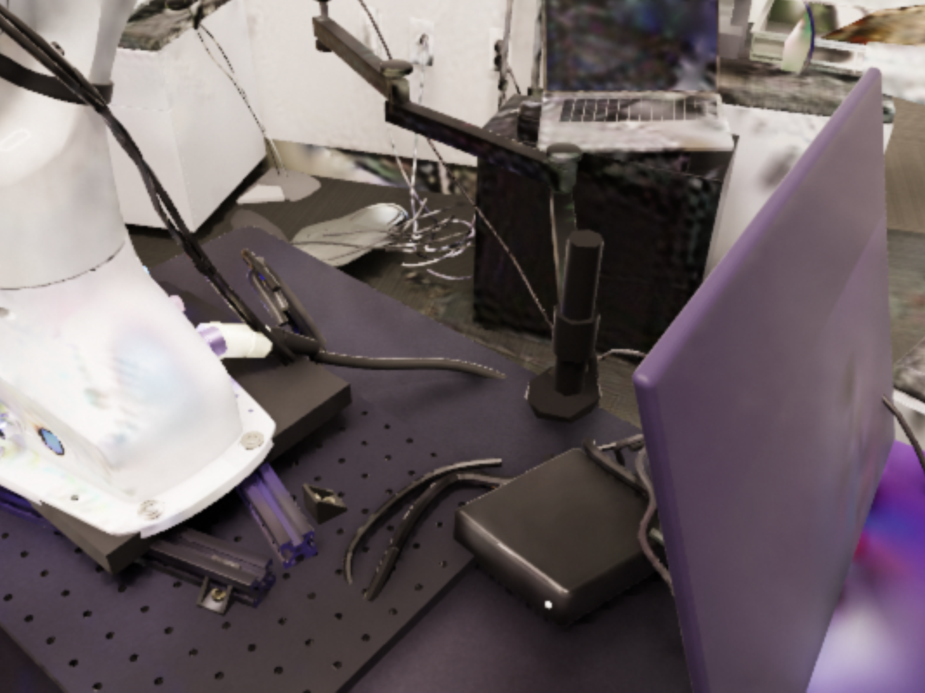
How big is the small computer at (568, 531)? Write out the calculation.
Physical span ~ 12.0 cm
Opposite edges: (494, 577), (635, 491)
Span in pixels = sqrt((635 - 494)**2 + (577 - 491)**2) = 165 px
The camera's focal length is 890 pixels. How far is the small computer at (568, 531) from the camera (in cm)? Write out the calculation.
Distance = focal length * physical span / span in pixels = 890 * 12.0 / 165 = 64.7 cm
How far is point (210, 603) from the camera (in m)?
0.586
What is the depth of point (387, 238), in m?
2.327
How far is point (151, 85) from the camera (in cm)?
213.8
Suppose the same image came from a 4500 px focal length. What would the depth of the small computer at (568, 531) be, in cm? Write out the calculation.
Distance = focal length * physical span / span in pixels = 4500 * 12.0 / 165 = 327.3 cm
